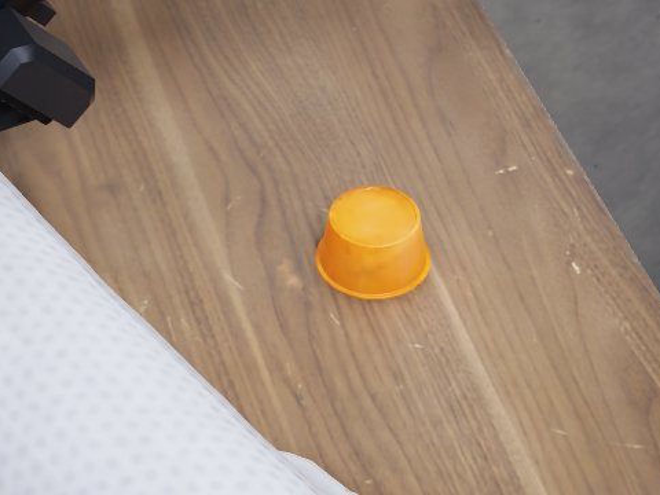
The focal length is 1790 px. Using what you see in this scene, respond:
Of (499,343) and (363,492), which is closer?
(363,492)

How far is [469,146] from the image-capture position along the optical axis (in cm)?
104.1

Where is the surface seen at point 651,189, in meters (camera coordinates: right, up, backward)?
(0.335, 0.061, -1.881)

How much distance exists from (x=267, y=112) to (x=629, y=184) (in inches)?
34.51

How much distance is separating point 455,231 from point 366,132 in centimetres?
9.7

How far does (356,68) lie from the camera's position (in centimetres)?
109.3

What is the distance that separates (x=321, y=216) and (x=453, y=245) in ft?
0.248

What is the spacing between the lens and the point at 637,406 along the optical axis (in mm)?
898

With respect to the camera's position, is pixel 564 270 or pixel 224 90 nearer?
pixel 564 270

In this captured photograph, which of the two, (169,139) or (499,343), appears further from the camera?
(169,139)

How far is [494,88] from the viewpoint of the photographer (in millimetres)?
1080

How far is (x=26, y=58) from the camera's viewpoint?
0.852m

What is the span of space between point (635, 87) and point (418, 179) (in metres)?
0.807

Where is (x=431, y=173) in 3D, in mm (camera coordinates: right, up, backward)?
(58, 42, -1023)

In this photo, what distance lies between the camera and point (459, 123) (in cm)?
105.6

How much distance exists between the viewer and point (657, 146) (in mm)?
1841

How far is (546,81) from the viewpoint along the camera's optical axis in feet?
5.695
